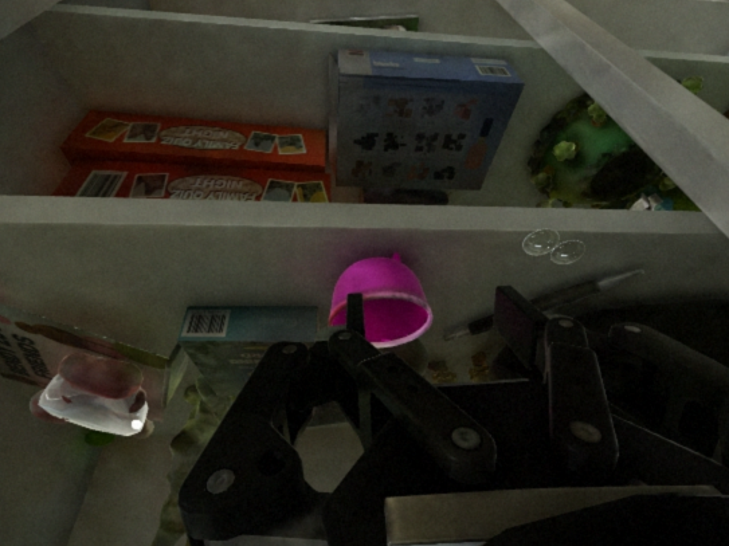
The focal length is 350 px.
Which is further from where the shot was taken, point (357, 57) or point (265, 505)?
point (357, 57)

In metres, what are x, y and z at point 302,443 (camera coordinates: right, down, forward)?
(-0.085, 0.232, 0.488)

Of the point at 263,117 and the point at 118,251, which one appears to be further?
the point at 263,117

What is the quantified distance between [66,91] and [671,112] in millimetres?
570

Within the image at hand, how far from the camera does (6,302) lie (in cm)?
22.0

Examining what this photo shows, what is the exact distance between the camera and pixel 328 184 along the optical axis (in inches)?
15.45

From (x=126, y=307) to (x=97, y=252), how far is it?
57mm

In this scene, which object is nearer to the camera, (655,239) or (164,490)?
(655,239)

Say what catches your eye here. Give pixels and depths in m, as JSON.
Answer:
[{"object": "blue box", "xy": [384, 134], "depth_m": 0.387}, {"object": "package", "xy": [38, 345], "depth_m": 0.243}, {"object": "red game boxes", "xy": [102, 136], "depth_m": 0.378}]

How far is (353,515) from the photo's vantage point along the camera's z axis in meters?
0.066

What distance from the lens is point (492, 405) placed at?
0.299ft

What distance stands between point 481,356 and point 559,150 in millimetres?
281

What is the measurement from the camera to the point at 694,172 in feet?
0.738

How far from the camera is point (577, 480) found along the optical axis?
7.0 centimetres

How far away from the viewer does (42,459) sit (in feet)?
1.201

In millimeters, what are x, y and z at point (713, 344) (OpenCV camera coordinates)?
(247, 50, 251)

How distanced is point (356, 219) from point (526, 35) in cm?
67.0

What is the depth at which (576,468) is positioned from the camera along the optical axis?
71 mm
